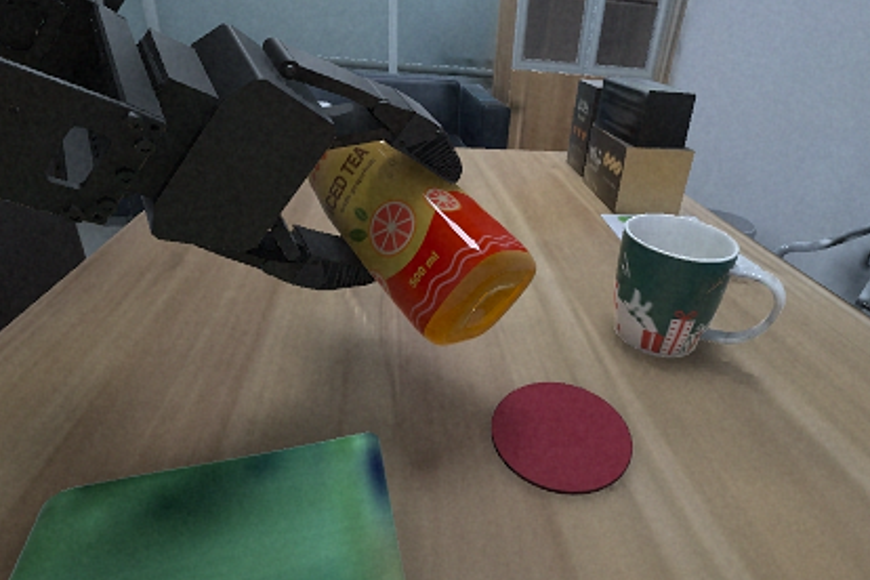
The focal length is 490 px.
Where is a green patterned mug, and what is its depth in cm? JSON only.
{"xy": [675, 307], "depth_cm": 37.7}
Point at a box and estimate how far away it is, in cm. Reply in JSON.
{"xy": [631, 169], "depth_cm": 67.6}
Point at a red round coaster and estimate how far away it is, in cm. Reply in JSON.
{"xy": [532, 440], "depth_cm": 31.0}
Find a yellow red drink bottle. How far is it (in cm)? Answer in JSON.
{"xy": [469, 270], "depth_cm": 24.5}
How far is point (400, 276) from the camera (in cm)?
26.0
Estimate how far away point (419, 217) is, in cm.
26.2
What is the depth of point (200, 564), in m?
0.203
